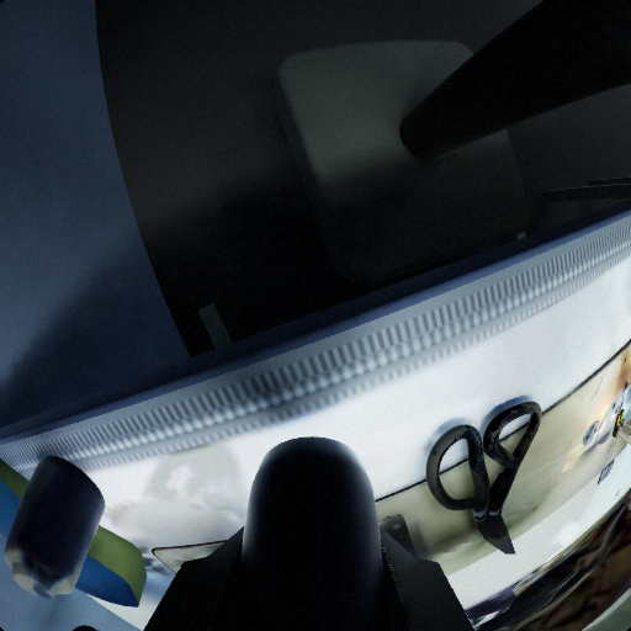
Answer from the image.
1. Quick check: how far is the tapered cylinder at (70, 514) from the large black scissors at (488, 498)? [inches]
11.1 in
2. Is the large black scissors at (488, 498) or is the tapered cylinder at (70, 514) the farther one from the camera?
the large black scissors
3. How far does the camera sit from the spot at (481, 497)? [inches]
6.7 in
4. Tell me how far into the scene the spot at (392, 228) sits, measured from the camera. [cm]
63.6 cm
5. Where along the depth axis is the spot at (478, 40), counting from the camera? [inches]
29.3 in
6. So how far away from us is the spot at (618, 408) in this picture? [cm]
19.8 cm
